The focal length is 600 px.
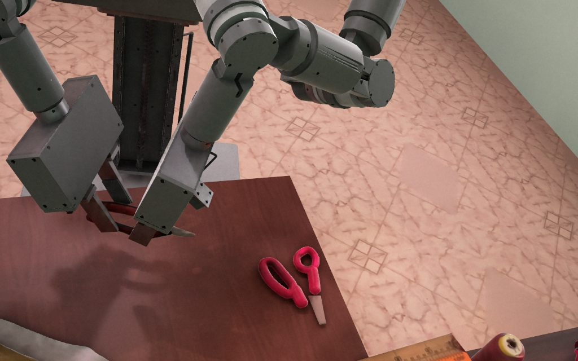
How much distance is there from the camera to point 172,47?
128.5cm

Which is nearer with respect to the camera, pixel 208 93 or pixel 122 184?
pixel 208 93

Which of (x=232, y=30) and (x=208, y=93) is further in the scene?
(x=208, y=93)

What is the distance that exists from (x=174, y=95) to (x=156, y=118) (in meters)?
0.116

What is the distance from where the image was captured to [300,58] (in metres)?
0.657

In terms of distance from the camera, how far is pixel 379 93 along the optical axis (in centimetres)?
80.7

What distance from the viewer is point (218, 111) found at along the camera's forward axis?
62.8 cm

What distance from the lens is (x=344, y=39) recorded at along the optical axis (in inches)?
28.24

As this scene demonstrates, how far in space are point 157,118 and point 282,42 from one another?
855 mm

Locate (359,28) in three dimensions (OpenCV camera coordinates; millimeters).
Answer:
(98, -210, 836)

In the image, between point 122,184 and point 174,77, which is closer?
point 122,184

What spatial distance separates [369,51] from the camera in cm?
87.3

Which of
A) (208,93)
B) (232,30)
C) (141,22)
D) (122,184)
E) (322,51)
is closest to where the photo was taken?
(232,30)

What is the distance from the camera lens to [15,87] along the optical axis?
651 mm

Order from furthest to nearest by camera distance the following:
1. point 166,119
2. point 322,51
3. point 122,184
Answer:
point 166,119, point 122,184, point 322,51

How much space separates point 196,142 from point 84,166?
147mm

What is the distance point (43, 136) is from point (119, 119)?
5.36 inches

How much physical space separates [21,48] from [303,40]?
0.294 m

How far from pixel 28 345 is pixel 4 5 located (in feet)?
1.270

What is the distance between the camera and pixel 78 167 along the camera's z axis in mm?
699

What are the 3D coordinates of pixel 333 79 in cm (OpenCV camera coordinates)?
(5.2, -11.8, 70.7)

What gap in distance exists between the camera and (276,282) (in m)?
0.852

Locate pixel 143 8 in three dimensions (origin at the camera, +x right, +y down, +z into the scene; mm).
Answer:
(-223, -264, 925)
